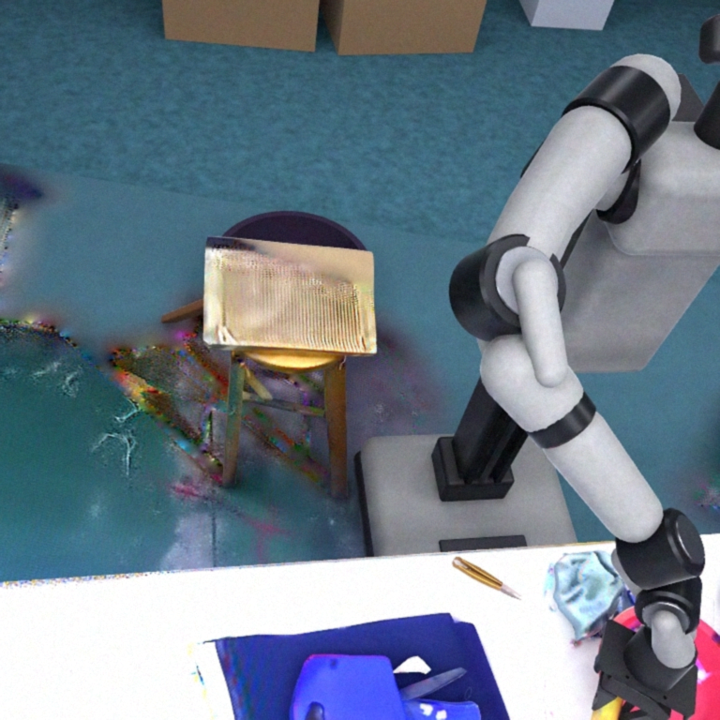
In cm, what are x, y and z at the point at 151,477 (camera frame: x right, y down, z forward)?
(-52.0, 29.3, 188.7)

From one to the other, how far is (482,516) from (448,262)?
1012 mm

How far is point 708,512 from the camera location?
2035mm

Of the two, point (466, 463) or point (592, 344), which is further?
point (466, 463)

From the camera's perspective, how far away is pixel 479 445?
5.132 feet

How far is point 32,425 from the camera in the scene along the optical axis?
1.931 metres

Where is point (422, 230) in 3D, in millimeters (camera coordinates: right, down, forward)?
(210, -438, 2556)

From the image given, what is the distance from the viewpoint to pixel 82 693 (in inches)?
34.57

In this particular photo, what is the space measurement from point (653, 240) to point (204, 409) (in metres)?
1.402

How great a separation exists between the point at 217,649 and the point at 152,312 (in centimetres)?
144.4

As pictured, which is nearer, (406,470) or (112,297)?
(406,470)

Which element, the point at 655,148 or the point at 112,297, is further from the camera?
the point at 112,297

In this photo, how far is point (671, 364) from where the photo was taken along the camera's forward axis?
2.336m

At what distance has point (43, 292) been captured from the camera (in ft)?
7.188

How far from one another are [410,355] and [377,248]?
43.9 centimetres

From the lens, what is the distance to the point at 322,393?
82.85 inches

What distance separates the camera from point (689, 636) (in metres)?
0.730
